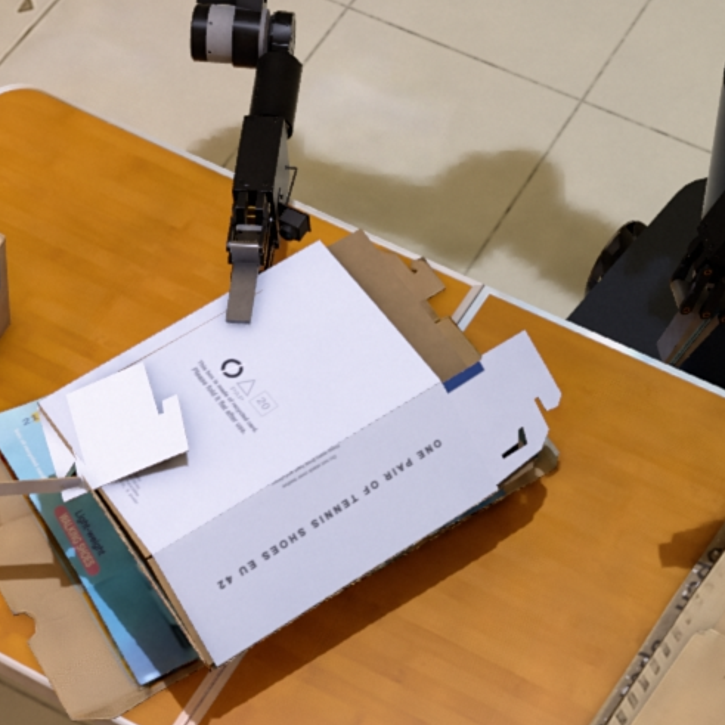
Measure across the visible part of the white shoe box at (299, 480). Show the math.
True size ≈ 30.0 cm
Edge pixels: (193, 313), (361, 578)
Size in the image = √((361 - 193)² + (578 - 313)²) = 314 px
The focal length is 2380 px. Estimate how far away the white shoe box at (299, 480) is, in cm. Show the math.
Distance from the camera = focal length × true size / size in the image = 2380 × 30.0 / 314 = 227.4 cm
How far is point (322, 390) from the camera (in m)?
2.186
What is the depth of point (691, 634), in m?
2.175
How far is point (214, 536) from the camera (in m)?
2.105
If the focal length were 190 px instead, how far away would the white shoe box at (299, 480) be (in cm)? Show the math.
Distance from the camera = focal length × true size / size in the image = 190 × 30.0 / 314 = 18.2 cm
